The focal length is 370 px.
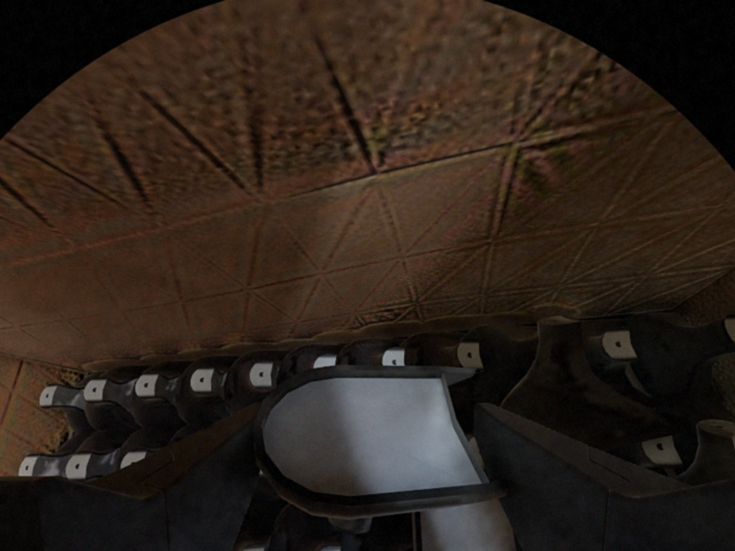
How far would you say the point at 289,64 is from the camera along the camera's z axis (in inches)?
2.70

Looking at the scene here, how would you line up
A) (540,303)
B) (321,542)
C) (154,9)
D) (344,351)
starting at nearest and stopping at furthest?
(154,9)
(321,542)
(540,303)
(344,351)

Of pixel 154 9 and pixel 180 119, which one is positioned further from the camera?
pixel 180 119

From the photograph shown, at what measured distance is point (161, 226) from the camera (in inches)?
4.67

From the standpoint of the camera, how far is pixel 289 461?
0.298ft

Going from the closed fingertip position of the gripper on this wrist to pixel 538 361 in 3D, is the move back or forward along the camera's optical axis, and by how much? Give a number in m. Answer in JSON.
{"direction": "forward", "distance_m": 0.053}

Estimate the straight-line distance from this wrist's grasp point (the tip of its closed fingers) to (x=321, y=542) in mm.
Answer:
110

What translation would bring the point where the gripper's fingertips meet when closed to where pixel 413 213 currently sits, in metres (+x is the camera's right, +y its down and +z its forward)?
(0.016, -0.065, 0.015)

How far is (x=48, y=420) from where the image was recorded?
0.270 meters

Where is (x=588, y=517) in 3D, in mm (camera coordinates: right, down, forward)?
(38, 41, 65)

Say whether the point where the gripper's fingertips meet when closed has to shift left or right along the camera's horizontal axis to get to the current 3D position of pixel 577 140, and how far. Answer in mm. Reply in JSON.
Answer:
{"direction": "right", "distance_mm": 55}

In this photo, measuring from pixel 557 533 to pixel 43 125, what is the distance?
133mm

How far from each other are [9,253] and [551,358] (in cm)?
21.3

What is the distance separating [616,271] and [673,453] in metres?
0.079

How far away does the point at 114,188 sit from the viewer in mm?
98

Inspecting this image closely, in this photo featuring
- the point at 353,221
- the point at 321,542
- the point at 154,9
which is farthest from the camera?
the point at 321,542

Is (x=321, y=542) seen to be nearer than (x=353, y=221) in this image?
No

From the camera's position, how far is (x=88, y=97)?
0.231 ft

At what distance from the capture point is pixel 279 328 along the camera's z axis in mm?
225

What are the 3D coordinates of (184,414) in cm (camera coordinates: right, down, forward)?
(-12.1, 9.2, 23.9)

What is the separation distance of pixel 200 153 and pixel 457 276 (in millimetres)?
124

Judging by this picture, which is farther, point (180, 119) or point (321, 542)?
point (321, 542)

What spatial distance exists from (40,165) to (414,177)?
3.75 inches

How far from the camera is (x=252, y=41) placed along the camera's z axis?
63 mm

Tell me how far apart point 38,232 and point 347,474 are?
0.399 feet

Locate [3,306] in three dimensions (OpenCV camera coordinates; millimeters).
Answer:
(-175, 15, 172)

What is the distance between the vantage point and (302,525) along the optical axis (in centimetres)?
19.2
